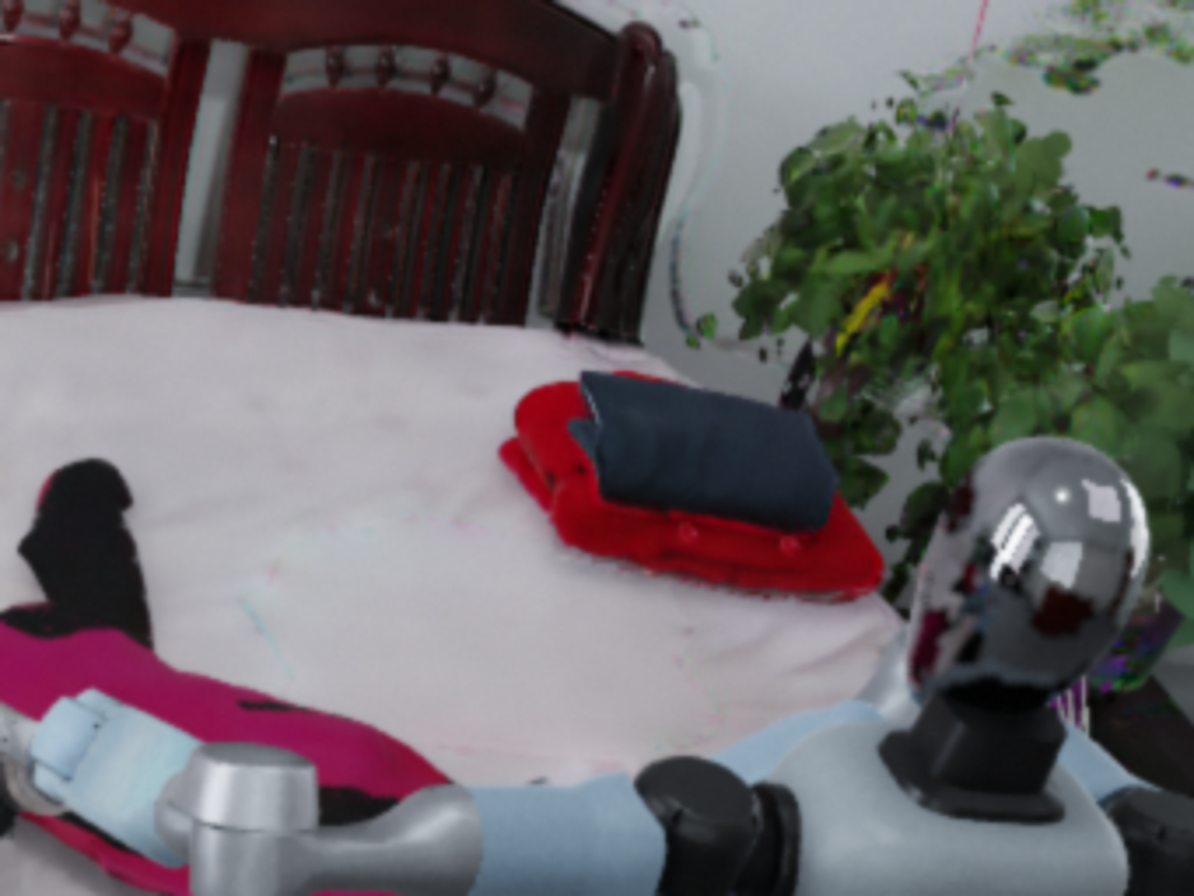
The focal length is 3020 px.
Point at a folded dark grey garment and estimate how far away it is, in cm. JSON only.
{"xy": [663, 425], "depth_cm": 346.3}
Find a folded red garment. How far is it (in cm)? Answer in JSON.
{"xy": [856, 568], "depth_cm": 349.4}
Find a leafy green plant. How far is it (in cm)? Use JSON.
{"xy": [933, 243], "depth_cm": 353.4}
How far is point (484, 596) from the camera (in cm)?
338.9
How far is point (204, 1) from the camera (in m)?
3.75
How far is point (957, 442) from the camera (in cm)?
348.1
